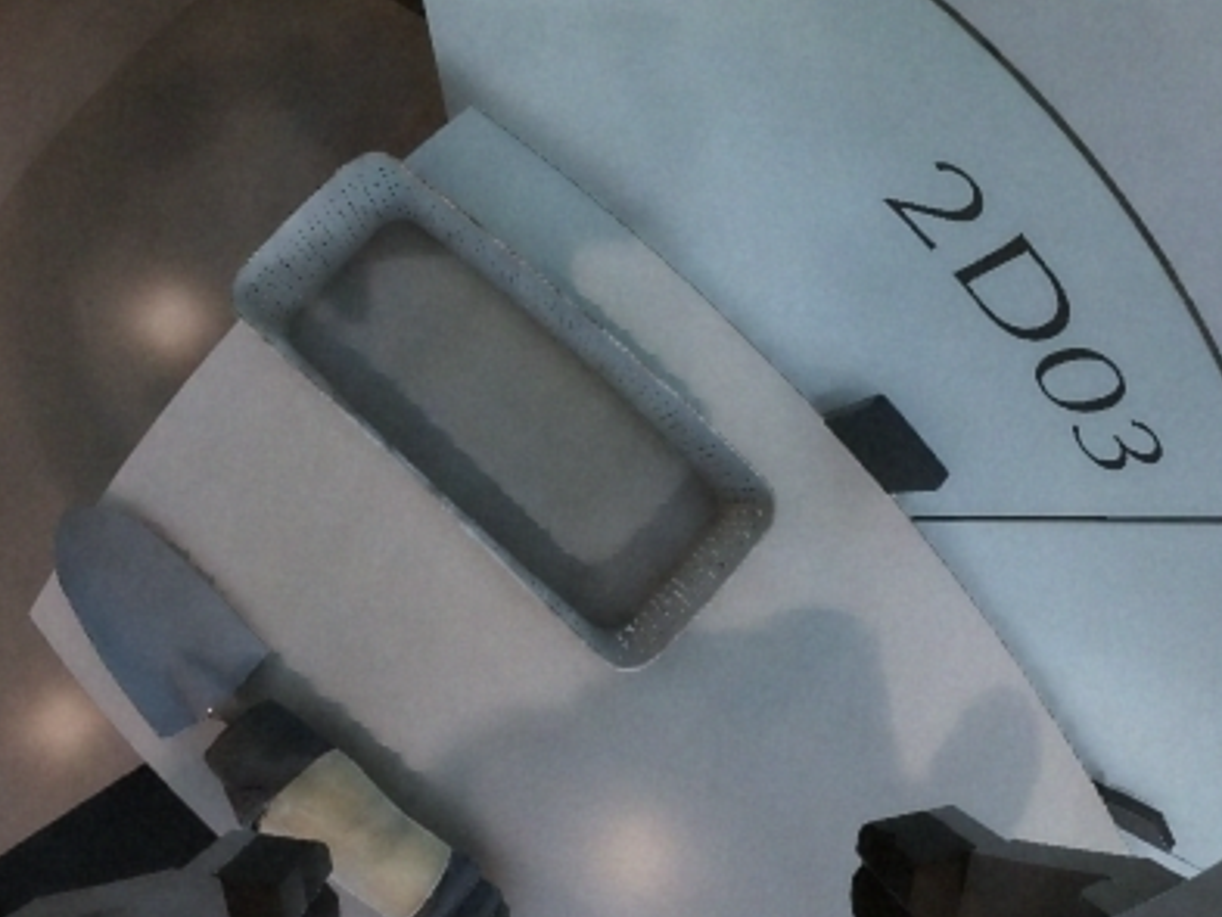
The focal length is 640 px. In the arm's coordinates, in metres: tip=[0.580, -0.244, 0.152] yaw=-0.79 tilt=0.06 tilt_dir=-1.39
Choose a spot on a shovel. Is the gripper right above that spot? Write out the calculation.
Shovel: at (377, 853)
Going straight down, the gripper lands at: (552, 627)
Gap right in the image ≈ -0.082 m
Gap up in the image ≈ -0.093 m
Image right, in the arm's axes = (cos(yaw), sin(yaw)) = (cos(-0.79), sin(-0.79)) = (0.704, -0.710)
Image up, in the arm's axes = (-sin(yaw), cos(yaw)) = (0.710, 0.704)
Move = gap right · image right + gap up · image up = -0.082 · (0.704, -0.710) + (-0.093) · (0.710, 0.704) = (-0.124, -0.007) m
Goal = tip + move = (0.580, -0.244) + (-0.124, -0.007) = (0.456, -0.251) m
Distance to move = √((-0.124)² + (-0.007)²) = 0.124 m
Lined up (within 0.02 m)? 0.124 ≥ 0.02, so no
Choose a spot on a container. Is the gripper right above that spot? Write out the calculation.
Container: at (492, 446)
Going straight down, the gripper lands at: (552, 627)
Gap right in the image ≈ -0.026 m
Gap up in the image ≈ 0.089 m
Image right, in the arm's axes = (cos(yaw), sin(yaw)) = (cos(-0.79), sin(-0.79)) = (0.704, -0.710)
Image up, in the arm's axes = (-sin(yaw), cos(yaw)) = (0.710, 0.704)
Move = gap right · image right + gap up · image up = -0.026 · (0.704, -0.710) + 0.089 · (0.710, 0.704) = (0.045, 0.081) m
Goal = tip + move = (0.580, -0.244) + (0.045, 0.081) = (0.625, -0.163) m
Distance to move = √(0.045² + 0.081²) = 0.093 m
Lined up (within 0.02 m)? 0.093 ≥ 0.02, so no
